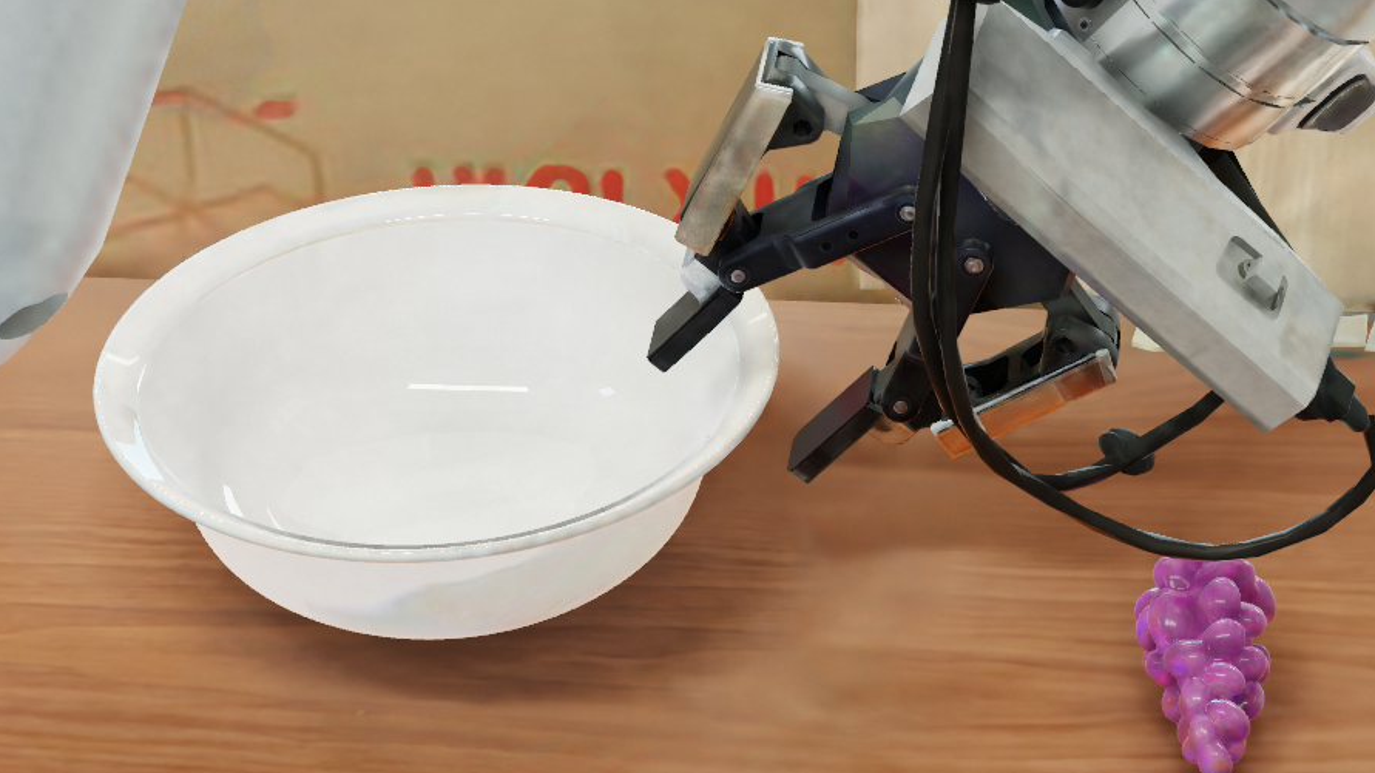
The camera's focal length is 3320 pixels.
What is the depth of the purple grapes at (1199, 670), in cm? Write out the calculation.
Actual size ≈ 3.6 cm
Edges: (1145, 669), (1269, 672)
Apparent size = sqrt((1269 - 1145)^2 + (672 - 669)^2) = 124 px
Depth = focal length * actual size / apparent size = 3320 * 3.6 / 124 = 96.4 cm
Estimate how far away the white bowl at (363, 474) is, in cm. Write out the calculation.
Actual size ≈ 20.0 cm
Edges: (95, 411), (761, 411)
Apparent size = 761 - 95 = 666 px
Depth = focal length * actual size / apparent size = 3320 * 20.0 / 666 = 99.7 cm
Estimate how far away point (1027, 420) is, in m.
0.978
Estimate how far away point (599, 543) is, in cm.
96.8
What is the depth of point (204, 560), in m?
1.049
